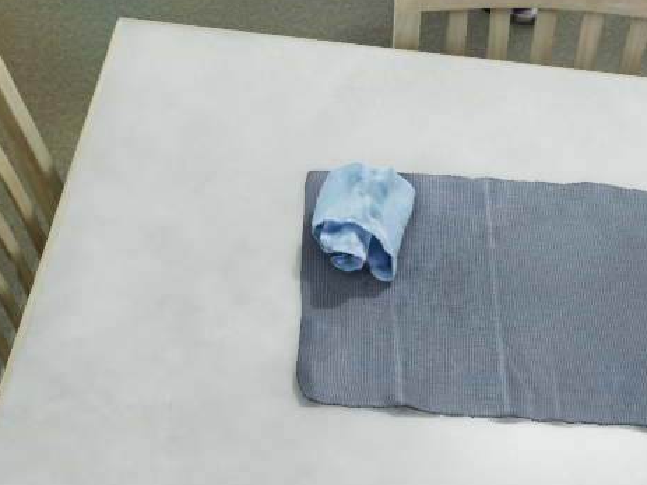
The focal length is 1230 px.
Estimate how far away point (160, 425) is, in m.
1.25
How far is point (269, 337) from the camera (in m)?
1.32
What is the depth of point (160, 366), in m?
1.29
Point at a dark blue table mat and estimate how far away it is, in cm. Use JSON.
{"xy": [467, 308], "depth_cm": 135.8}
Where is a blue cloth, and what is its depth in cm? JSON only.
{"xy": [366, 235], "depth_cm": 136.1}
